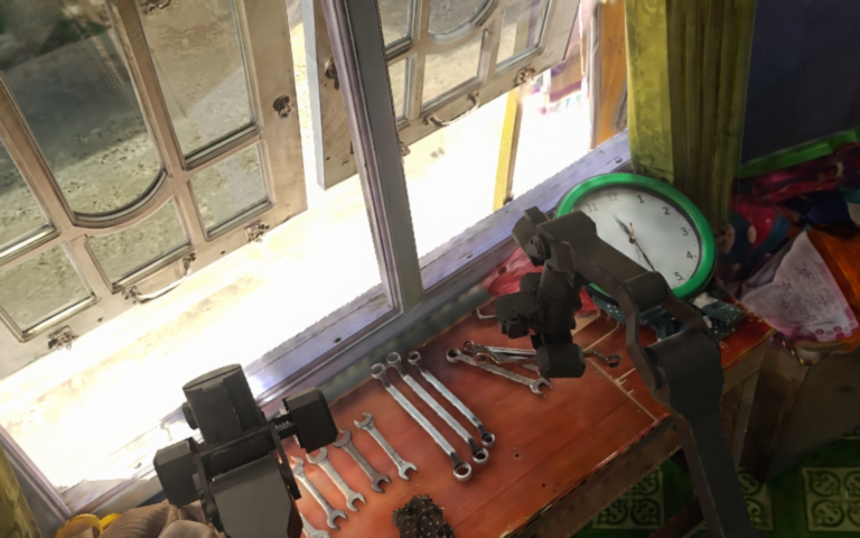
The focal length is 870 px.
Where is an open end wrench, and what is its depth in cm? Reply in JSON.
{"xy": [333, 475], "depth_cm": 125.0}
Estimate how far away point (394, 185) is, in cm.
118.7
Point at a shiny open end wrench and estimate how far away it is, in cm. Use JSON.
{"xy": [393, 454], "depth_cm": 126.4}
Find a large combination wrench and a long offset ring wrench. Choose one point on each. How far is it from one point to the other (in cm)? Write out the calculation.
Large combination wrench: pixel (538, 383), depth ≈ 131.9 cm
Long offset ring wrench: pixel (480, 462), depth ≈ 123.5 cm
Gap in the image plane ≈ 13.6 cm
Depth gap = 131.9 − 123.5 = 8.4 cm
Straight-line distance = √(gap in the image plane² + depth gap²) = √(13.6² + 8.4²) = 16.0 cm
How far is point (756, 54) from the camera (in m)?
1.684
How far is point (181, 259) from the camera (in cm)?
137.5
